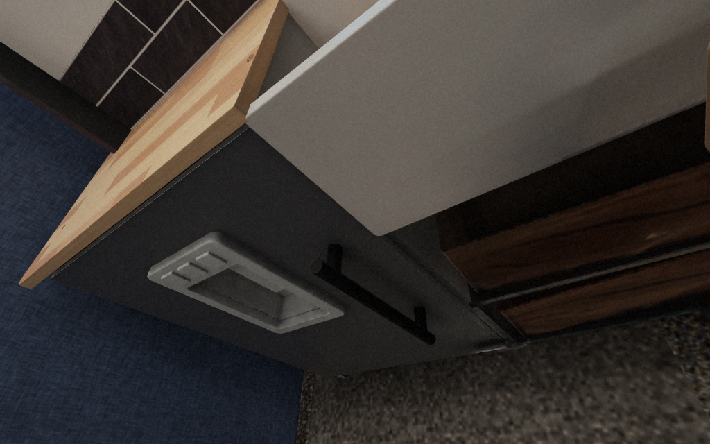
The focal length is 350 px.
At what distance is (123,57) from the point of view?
42.5 centimetres

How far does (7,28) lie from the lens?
402 millimetres

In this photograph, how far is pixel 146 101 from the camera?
18.62 inches

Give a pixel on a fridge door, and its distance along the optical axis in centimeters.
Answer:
(233, 264), 32.4 centimeters

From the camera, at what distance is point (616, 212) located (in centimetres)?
29.0

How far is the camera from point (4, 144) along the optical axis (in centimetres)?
45.6

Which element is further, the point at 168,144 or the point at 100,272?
the point at 100,272

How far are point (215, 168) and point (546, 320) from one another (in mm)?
459

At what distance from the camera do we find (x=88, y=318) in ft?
1.51

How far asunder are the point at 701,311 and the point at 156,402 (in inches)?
28.54

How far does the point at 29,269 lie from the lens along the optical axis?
394 millimetres

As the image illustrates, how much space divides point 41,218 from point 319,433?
0.58 metres

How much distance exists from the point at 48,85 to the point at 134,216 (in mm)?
305

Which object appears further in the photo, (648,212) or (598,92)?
(648,212)

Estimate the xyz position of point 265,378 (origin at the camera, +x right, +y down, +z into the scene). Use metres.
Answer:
(-0.167, 0.293, 0.648)

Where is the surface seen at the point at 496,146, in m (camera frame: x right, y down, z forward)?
(0.089, -0.047, 0.216)

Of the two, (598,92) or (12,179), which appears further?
(12,179)

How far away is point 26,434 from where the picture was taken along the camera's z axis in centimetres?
37.8
